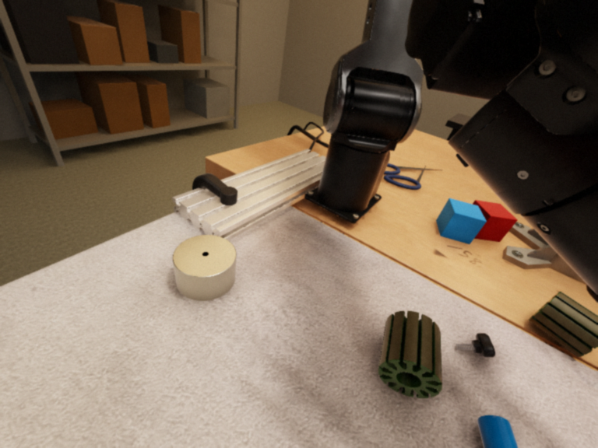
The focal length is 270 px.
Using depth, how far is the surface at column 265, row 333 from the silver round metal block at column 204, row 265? about 7cm
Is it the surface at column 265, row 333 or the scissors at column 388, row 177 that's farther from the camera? the scissors at column 388, row 177
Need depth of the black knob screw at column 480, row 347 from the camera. about 22cm
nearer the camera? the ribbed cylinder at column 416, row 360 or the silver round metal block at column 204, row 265 the ribbed cylinder
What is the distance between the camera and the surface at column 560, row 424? about 20cm
